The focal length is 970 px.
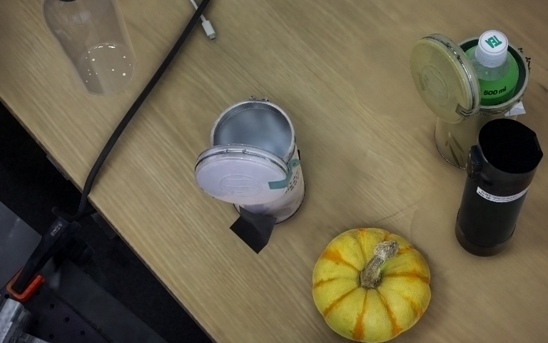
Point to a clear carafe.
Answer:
(93,60)

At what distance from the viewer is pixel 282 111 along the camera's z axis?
3.395ft

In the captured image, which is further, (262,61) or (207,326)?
(262,61)

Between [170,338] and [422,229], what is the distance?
2.770 ft

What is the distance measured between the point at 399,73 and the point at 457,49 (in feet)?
0.90

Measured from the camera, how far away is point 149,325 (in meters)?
1.86

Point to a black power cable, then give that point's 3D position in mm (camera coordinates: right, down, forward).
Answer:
(107, 146), at (-204, -30, 1191)

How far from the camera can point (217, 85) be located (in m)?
1.24

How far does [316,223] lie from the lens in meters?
1.15

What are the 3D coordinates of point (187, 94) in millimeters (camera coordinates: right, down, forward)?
(-111, -98, 1238)

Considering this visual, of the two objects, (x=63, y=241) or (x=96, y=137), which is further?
(x=96, y=137)

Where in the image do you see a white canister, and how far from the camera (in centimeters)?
[236, 167], 93.2 centimeters

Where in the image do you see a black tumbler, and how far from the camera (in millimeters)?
(495,230), 1038 millimeters

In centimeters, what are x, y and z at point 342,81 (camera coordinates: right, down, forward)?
(8.6, -11.3, 122.6)

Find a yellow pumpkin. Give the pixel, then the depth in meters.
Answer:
(372, 306), 1.031 meters

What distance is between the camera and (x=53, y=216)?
1.98 meters

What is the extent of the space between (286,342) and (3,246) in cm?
36.3

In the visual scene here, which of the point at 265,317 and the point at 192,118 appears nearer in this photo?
the point at 265,317

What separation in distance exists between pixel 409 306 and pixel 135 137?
41.3 cm

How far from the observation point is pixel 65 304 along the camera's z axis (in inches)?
44.04

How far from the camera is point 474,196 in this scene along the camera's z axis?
0.99 metres

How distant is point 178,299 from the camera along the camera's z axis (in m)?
1.12
